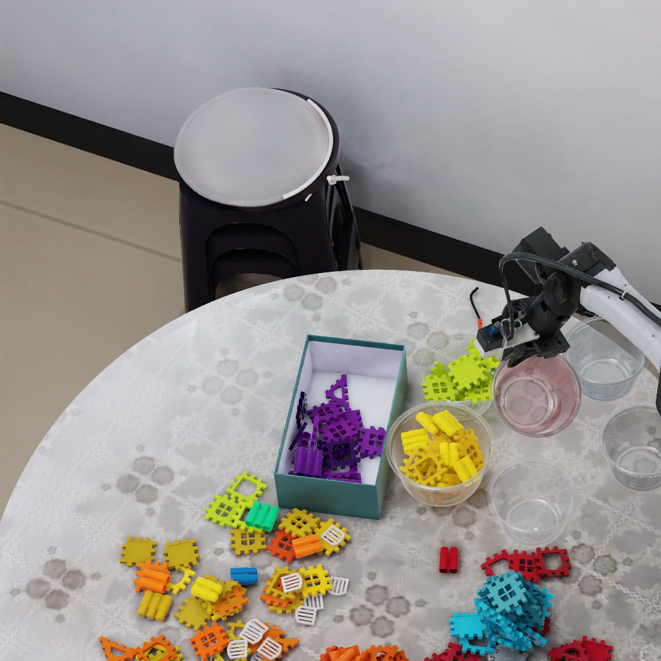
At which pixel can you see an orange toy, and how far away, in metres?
(310, 543), 3.512 metres

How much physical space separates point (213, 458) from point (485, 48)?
3.489ft

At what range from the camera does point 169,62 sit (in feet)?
15.531

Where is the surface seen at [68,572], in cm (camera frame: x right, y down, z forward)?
(-41.7, 38.5, 353.7)

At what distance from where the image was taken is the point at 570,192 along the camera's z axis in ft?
14.586

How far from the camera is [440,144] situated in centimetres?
452.2

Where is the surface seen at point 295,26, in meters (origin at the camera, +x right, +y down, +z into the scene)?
(-0.069, -0.607, 4.446)

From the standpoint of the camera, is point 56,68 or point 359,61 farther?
point 56,68

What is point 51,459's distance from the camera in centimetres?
367.3

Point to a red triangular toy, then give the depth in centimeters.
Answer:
(559,654), 337.4 centimeters

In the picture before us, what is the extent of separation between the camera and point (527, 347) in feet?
11.066

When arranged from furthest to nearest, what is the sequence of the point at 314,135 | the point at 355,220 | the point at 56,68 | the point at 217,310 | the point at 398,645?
1. the point at 56,68
2. the point at 355,220
3. the point at 314,135
4. the point at 217,310
5. the point at 398,645

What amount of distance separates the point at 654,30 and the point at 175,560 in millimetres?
1306

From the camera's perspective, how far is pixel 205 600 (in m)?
3.466

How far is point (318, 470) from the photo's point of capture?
358.0 cm

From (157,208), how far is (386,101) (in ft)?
2.438

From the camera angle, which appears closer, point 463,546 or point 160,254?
point 463,546

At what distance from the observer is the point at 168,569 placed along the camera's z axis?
3.529m

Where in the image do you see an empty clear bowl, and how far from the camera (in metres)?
(519,495), 3.558 metres

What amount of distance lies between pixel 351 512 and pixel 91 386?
521 mm

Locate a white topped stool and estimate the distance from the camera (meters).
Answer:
[295, 201], 4.239 meters
